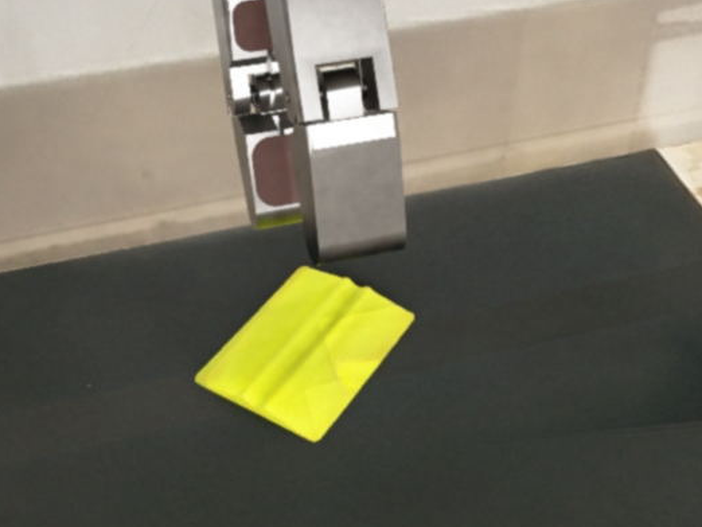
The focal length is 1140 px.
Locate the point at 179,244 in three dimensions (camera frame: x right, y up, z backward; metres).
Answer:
(-0.090, 0.010, -0.601)

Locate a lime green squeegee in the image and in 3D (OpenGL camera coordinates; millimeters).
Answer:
[301, 356], at (-23, -44, -540)

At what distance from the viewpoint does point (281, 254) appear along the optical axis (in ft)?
1.960

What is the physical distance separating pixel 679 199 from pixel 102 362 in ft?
1.082

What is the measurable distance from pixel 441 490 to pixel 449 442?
0.026 metres

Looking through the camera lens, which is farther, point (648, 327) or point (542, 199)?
point (542, 199)

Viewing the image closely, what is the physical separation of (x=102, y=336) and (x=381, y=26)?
0.779ft

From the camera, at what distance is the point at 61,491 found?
0.485m

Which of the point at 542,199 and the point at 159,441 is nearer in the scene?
the point at 159,441

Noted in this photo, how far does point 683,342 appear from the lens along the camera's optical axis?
562 mm

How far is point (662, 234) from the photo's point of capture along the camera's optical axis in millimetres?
620

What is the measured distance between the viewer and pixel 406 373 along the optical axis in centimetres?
54.1

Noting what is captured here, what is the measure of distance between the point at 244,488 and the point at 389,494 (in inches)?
2.46

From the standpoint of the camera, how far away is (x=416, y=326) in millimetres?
563

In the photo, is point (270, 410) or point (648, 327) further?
point (648, 327)

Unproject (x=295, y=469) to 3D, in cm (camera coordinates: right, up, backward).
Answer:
(-2.4, -9.0, -49.8)

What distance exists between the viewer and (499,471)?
0.501m

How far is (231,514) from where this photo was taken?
0.480 metres
